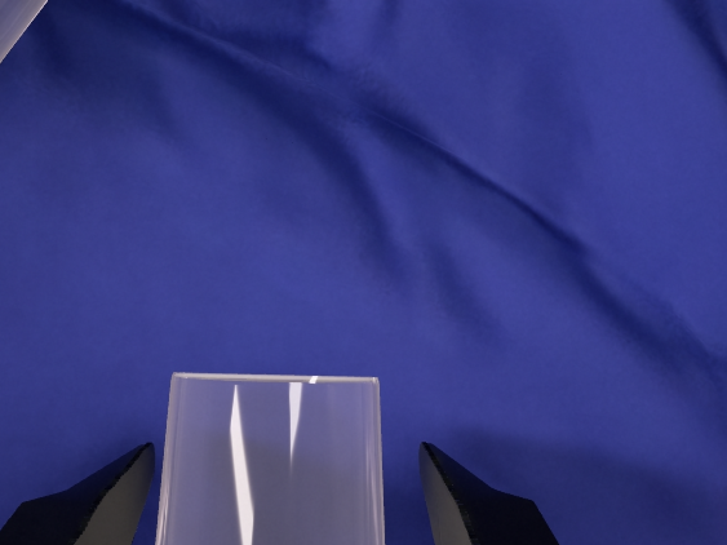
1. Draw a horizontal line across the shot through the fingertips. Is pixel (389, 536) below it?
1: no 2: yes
2
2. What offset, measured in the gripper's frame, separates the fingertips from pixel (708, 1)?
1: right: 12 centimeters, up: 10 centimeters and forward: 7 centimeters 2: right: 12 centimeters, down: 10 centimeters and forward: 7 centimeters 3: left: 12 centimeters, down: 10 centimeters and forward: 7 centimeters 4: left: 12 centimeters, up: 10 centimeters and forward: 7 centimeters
1
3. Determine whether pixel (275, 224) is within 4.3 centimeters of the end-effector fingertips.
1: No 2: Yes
1
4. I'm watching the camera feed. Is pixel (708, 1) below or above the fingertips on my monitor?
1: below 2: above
2
